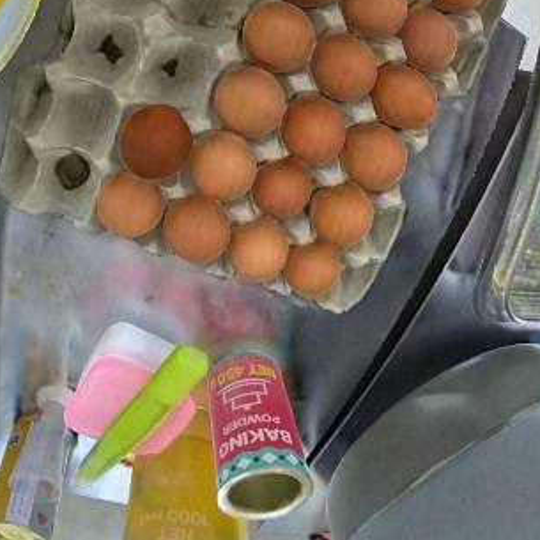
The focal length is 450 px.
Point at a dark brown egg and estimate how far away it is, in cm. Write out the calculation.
Location: (165, 135)
Edges: (122, 159), (189, 125)
Size in the image = sqrt((189 - 122)**2 + (159 - 125)**2) = 75 px
Actual size ~ 4.7 cm
Depth = focal length * actual size / size in the image = 450 * 4.7 / 75 = 28.2 cm
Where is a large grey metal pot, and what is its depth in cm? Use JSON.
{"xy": [533, 501], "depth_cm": 23.1}
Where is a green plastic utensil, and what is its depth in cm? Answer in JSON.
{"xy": [167, 395], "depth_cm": 33.2}
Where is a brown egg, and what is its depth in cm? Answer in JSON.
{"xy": [349, 55], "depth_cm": 25.0}
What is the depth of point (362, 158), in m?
0.285
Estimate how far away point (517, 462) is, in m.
0.261
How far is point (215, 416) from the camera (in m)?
0.370
